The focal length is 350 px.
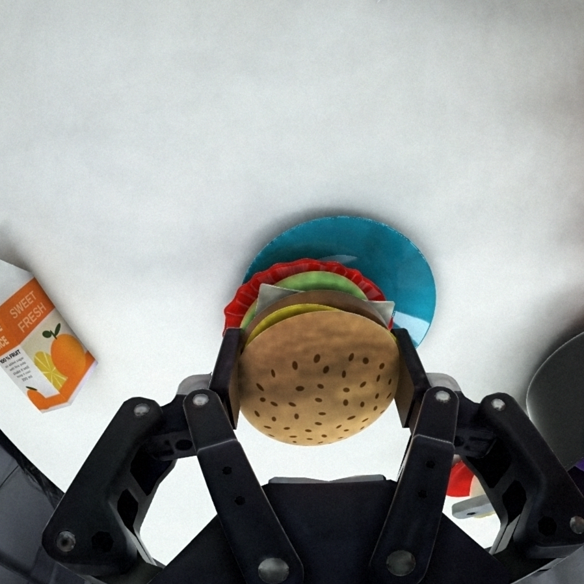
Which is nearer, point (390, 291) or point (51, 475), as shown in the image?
point (390, 291)

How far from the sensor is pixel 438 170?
5.55 inches

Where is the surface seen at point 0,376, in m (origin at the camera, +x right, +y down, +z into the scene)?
(-0.259, 0.077, 0.226)

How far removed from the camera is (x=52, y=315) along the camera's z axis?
18.0 centimetres

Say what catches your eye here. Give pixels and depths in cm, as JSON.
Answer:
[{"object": "toy burger", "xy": [297, 330], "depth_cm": 11.6}, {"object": "toy juice carton", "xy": [51, 371], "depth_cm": 16.6}]

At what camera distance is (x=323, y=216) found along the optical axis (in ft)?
0.506

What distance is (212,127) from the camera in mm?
135

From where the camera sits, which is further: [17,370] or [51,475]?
[51,475]

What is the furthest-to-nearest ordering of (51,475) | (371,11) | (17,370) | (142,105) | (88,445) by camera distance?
(51,475) > (88,445) > (17,370) > (142,105) > (371,11)

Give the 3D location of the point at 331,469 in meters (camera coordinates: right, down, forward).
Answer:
(0.031, 0.144, 0.254)

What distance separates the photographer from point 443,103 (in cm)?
12.6

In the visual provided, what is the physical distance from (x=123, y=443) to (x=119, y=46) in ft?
0.521

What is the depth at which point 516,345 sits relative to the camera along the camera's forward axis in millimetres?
189

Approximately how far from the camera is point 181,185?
0.148m

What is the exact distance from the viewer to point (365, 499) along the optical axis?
0.073 m

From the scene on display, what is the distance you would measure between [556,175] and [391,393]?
0.141 metres

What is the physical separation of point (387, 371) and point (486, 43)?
14.9 cm

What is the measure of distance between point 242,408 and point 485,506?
190 mm
